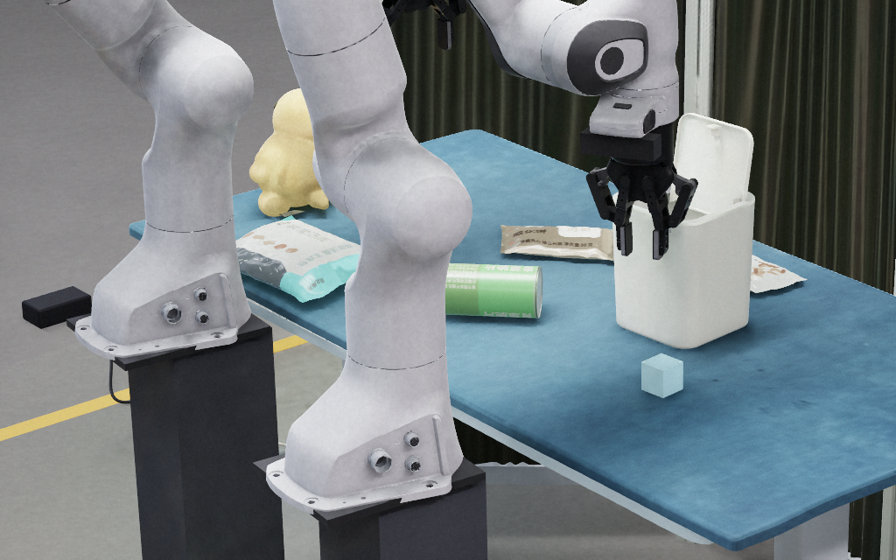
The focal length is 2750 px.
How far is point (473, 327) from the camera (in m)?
3.451
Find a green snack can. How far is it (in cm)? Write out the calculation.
Location: (480, 280)
Edge pixels: (493, 316), (494, 265)
Apparent span = sqrt((494 - 493)^2 + (316 - 265)^2) = 51 px
True span: about 6.5 cm
Distance from the camera = focal length * true span / apparent span = 2750 * 6.5 / 51 = 350.5 cm
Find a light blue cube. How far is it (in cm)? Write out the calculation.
Location: (662, 379)
Edge pixels: (641, 375), (683, 375)
Apparent span = 683 - 641 = 42 px
True span: about 4.9 cm
Distance from the camera = focal length * true span / apparent span = 2750 * 4.9 / 42 = 320.8 cm
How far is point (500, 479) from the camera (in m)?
4.416
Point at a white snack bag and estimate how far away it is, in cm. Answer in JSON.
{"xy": [759, 280], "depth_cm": 353.4}
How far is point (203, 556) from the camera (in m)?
3.528
